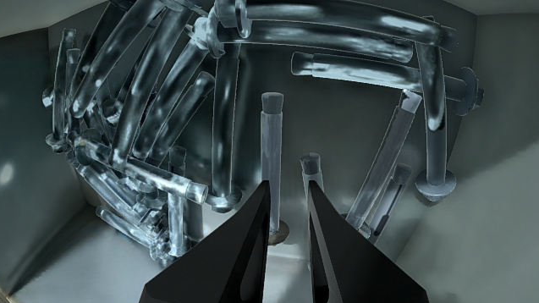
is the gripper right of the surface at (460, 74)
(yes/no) No
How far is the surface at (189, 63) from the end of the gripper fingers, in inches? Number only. 3
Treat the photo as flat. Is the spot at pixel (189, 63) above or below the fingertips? Above
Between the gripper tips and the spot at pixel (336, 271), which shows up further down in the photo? The spot at pixel (336, 271)
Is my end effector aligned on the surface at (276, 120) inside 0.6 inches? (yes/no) No
